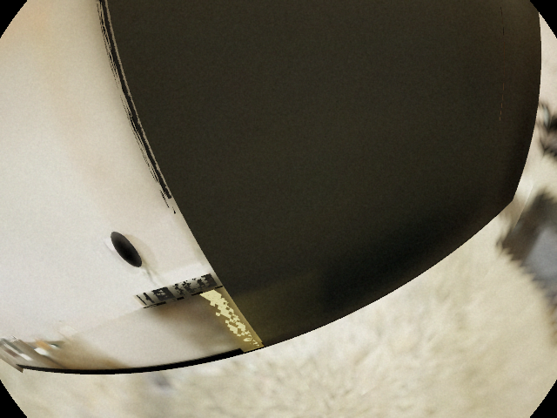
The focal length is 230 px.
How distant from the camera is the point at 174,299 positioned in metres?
1.044
